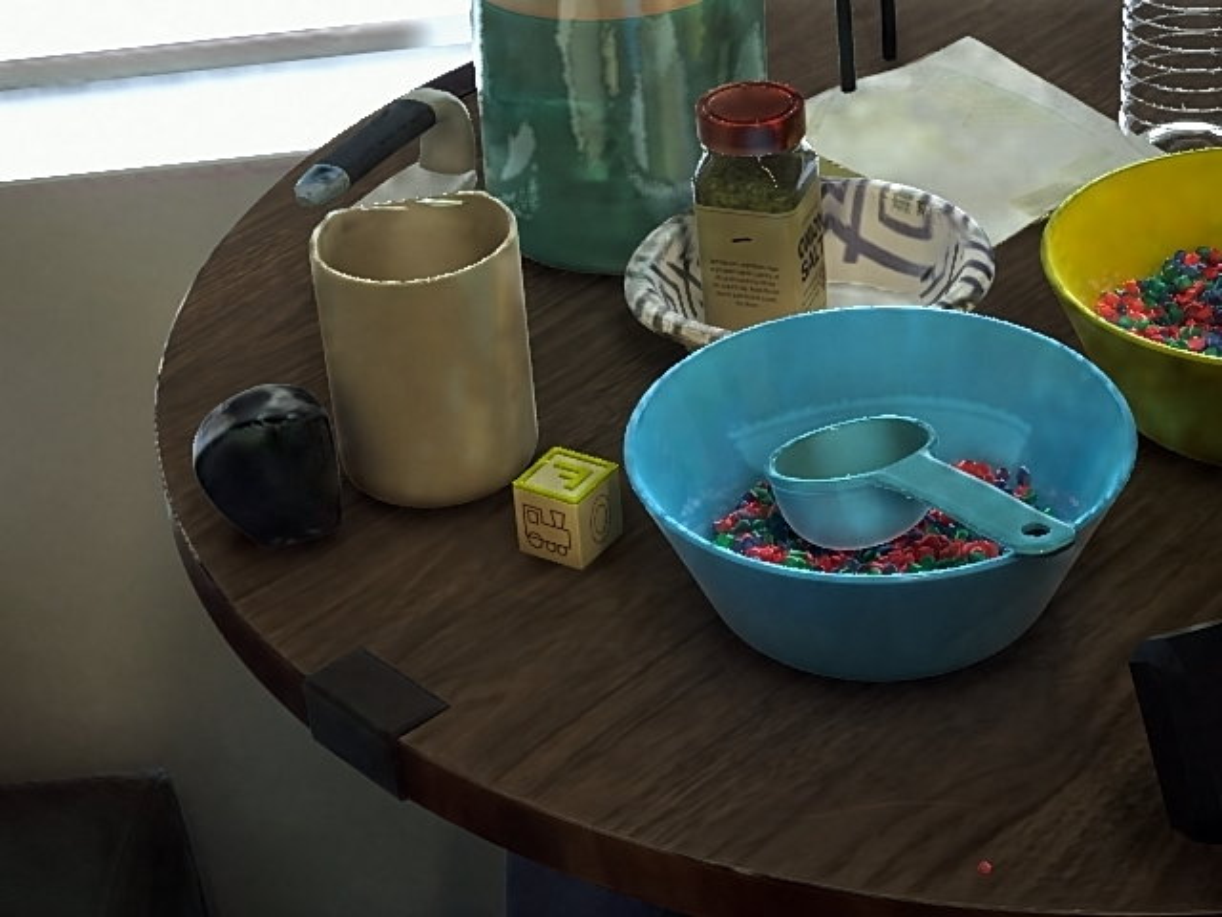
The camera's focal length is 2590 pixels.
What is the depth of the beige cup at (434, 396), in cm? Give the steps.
True size ≈ 12.1 cm
Edge pixels: (407, 199), (450, 506)
Size in the image = sqrt((450 - 407)^2 + (506 - 199)^2) = 310 px
Distance from the camera = focal length * true size / size in the image = 2590 * 12.1 / 310 = 101.1 cm
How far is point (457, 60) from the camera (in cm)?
183.0
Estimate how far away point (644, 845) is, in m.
0.828
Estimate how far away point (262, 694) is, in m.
1.970
